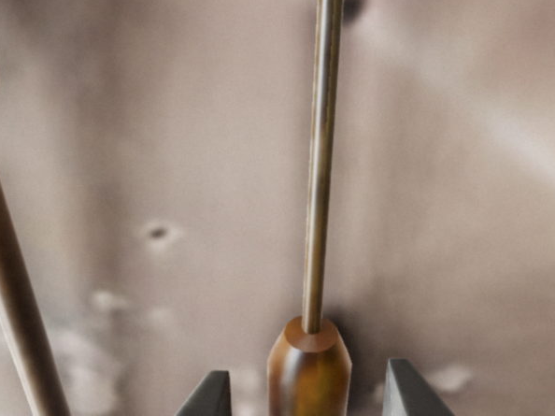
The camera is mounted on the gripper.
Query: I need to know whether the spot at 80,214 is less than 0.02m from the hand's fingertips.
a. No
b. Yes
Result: a
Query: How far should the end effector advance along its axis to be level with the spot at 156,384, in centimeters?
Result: 0.7cm
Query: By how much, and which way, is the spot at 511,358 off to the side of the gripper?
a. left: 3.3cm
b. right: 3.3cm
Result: b
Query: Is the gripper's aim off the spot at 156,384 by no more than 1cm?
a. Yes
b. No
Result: b
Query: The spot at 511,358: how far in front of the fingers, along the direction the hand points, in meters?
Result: 0.006m
